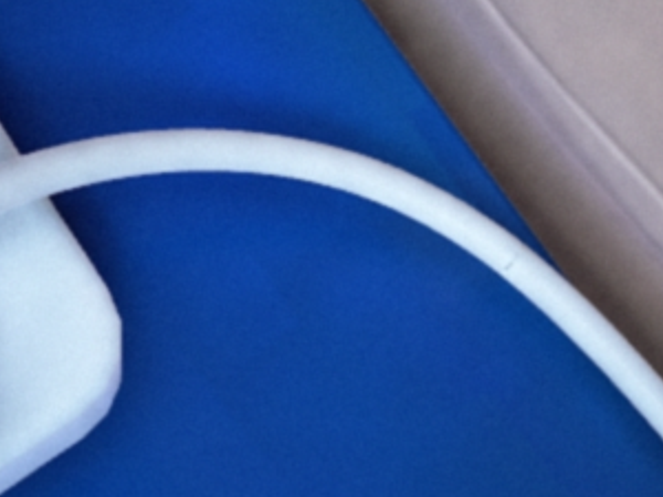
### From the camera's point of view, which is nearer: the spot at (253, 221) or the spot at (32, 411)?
the spot at (32, 411)

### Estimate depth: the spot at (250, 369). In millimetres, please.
230 millimeters

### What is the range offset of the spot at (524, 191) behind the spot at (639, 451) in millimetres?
42 millimeters

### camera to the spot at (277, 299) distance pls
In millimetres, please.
233 millimeters

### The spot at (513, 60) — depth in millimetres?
224 millimeters

